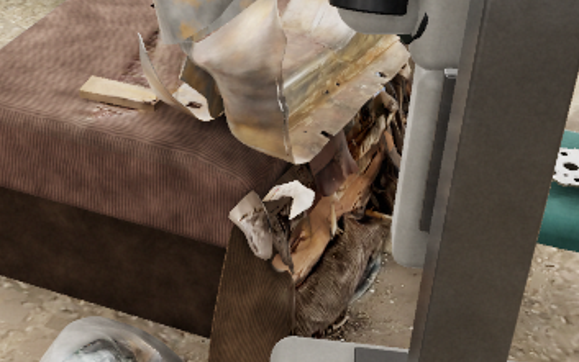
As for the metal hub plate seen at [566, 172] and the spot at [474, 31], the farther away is the metal hub plate seen at [566, 172].
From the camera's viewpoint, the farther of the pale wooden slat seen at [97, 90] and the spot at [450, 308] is the pale wooden slat seen at [97, 90].
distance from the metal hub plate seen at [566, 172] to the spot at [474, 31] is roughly 0.84m
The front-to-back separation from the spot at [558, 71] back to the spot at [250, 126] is 0.61m.
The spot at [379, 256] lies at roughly 2.22m from the camera.
